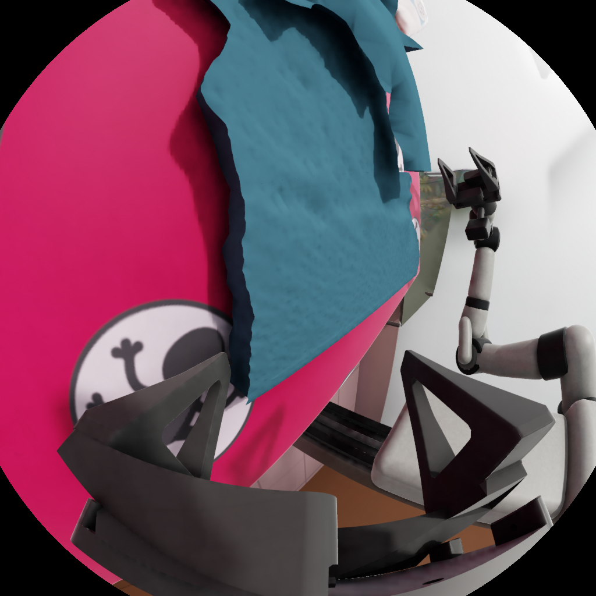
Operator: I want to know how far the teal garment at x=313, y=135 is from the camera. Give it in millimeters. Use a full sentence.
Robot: The camera sees the teal garment at x=313, y=135 at a depth of 117 mm.
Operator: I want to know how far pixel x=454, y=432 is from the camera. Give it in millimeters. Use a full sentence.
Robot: The camera sees pixel x=454, y=432 at a depth of 219 mm.
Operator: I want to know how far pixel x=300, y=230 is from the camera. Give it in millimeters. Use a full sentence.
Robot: The camera sees pixel x=300, y=230 at a depth of 116 mm.
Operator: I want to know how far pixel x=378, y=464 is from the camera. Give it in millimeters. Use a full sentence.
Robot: The camera sees pixel x=378, y=464 at a depth of 222 mm.
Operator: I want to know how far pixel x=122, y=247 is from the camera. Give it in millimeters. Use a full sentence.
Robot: The camera sees pixel x=122, y=247 at a depth of 78 mm.
